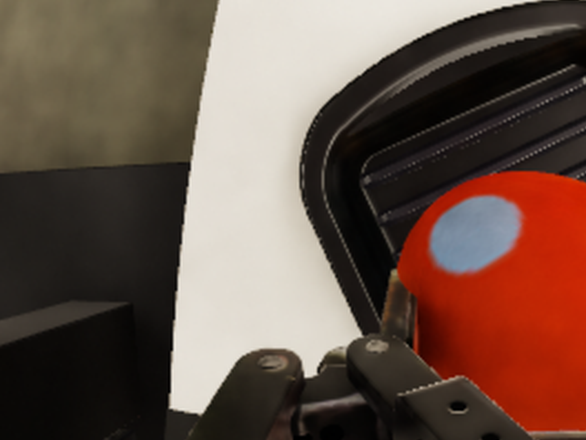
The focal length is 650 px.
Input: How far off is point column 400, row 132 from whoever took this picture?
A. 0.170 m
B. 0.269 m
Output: B. 0.269 m
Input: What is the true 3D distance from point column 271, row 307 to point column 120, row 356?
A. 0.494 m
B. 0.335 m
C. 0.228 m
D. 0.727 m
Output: D. 0.727 m
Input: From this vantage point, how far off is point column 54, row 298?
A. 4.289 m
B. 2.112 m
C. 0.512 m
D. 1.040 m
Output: D. 1.040 m
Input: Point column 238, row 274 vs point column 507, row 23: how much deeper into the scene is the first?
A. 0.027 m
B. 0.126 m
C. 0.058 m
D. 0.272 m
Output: C. 0.058 m
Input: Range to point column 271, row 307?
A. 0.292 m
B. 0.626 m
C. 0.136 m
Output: A. 0.292 m
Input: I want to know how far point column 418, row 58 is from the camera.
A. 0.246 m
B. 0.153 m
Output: A. 0.246 m
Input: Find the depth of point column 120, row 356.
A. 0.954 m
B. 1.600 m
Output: A. 0.954 m
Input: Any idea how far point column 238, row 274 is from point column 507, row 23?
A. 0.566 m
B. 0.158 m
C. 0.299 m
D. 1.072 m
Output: B. 0.158 m
